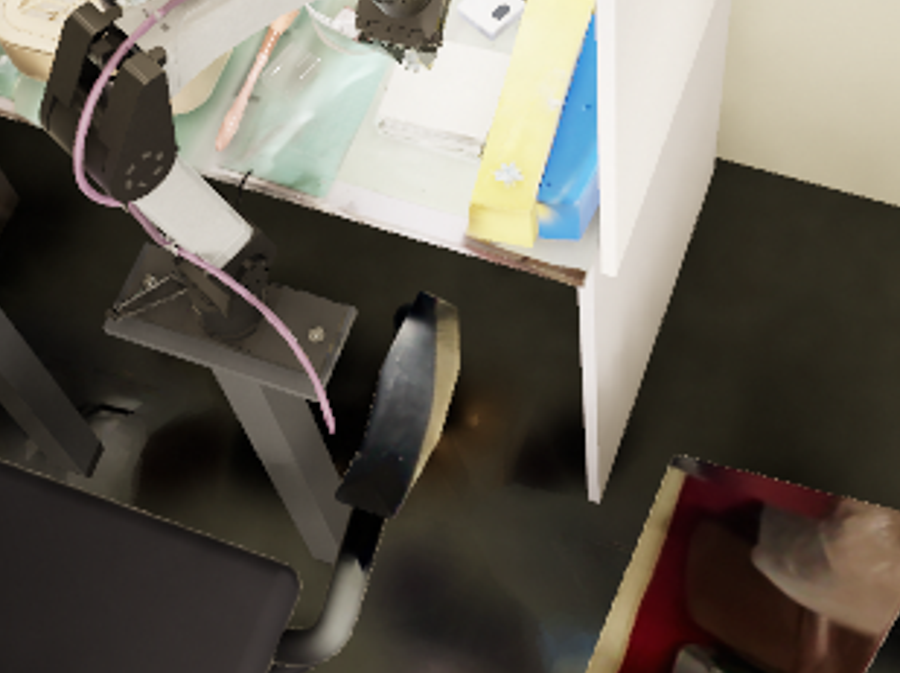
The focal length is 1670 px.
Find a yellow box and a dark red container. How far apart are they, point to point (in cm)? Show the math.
Yellow box: at (540, 112), depth ≈ 159.9 cm
Dark red container: at (811, 589), depth ≈ 170.1 cm
Gap in the image plane ≈ 55.8 cm
Depth gap = 170.1 − 159.9 = 10.2 cm
Total distance = √(gap in the image plane² + depth gap²) = √(55.8² + 10.2²) = 56.7 cm
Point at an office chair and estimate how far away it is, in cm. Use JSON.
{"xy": [190, 604], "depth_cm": 176.6}
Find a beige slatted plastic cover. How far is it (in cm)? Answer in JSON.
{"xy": [18, 45], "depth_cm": 170.8}
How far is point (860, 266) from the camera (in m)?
2.36
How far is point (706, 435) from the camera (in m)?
2.27
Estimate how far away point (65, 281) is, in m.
2.51
